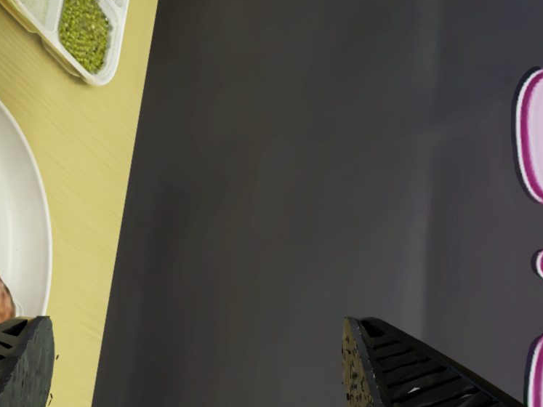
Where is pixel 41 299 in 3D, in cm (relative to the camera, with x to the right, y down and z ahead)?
(-15.2, 6.3, 57.7)

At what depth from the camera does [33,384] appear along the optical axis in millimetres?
129

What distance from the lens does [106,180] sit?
0.728 metres

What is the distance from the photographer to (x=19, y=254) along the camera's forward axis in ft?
1.918

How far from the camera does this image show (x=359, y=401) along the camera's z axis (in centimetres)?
12.6

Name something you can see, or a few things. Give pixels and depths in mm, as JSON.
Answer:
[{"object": "white divided tray", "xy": [70, 64], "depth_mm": 651}]

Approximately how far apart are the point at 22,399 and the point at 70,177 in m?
0.567

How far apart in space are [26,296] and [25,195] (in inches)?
2.64

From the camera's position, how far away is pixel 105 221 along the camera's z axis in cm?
72.2

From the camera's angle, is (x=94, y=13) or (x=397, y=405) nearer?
(x=397, y=405)

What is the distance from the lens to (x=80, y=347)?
0.675 meters

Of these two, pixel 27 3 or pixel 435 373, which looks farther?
pixel 27 3

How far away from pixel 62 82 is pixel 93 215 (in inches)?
4.29

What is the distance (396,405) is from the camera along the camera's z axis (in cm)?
11.3

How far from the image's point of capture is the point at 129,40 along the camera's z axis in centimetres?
78.1

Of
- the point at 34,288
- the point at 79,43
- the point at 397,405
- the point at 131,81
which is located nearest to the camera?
the point at 397,405

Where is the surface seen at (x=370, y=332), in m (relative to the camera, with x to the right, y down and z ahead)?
(0.015, 0.020, 0.134)

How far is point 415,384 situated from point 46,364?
0.058 meters
